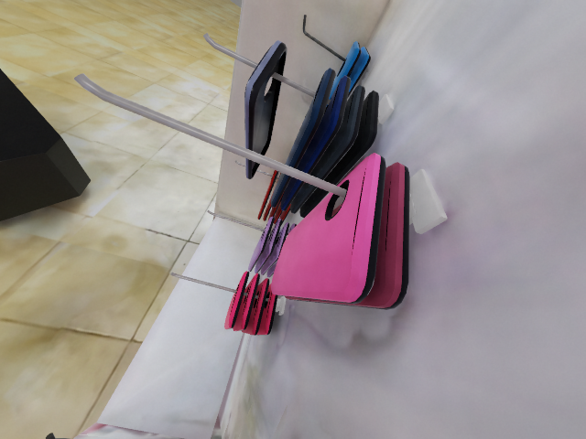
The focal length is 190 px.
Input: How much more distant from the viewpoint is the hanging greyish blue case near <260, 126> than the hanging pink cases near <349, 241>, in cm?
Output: ~11.9 centimetres
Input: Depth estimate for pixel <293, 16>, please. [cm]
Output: ~29.1 centimetres
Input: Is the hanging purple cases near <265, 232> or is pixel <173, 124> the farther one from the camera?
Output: the hanging purple cases near <265, 232>
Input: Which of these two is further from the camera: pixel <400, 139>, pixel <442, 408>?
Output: pixel <400, 139>
